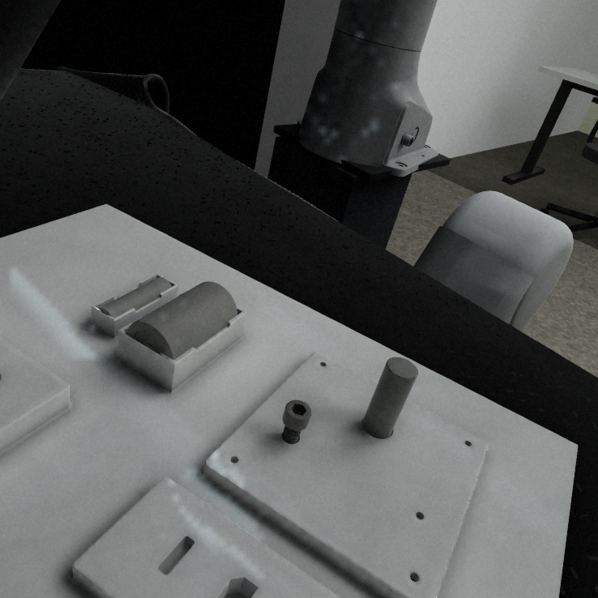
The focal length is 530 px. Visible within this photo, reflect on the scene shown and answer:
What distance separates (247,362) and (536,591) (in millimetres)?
180

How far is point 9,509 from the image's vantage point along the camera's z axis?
209 mm

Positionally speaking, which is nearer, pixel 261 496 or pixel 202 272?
pixel 261 496

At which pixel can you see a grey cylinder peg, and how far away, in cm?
[382, 407], 26.5 cm

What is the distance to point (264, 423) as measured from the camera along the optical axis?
0.870ft

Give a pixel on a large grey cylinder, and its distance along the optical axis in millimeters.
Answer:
(208,306), 297 millimeters

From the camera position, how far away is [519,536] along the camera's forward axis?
252 millimetres

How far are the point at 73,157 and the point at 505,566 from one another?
48.7 centimetres

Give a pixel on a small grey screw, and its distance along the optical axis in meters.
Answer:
(299, 421), 0.247 meters

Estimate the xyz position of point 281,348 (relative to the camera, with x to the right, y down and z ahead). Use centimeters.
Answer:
(-1.1, 3.1, 33.0)

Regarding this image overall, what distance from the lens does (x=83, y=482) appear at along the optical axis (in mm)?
226

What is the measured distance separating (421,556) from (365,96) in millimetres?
541

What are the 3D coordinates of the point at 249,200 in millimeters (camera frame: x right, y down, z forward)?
(-48, -97, 521)

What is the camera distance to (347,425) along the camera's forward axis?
27.7cm

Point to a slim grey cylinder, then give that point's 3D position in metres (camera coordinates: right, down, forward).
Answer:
(139,295), at (-0.096, -0.002, 0.318)

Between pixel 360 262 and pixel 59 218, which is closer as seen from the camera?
pixel 59 218

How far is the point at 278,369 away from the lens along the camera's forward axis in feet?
1.029

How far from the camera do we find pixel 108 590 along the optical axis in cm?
18.5

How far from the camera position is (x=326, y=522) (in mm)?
227

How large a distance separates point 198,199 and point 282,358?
0.234 metres
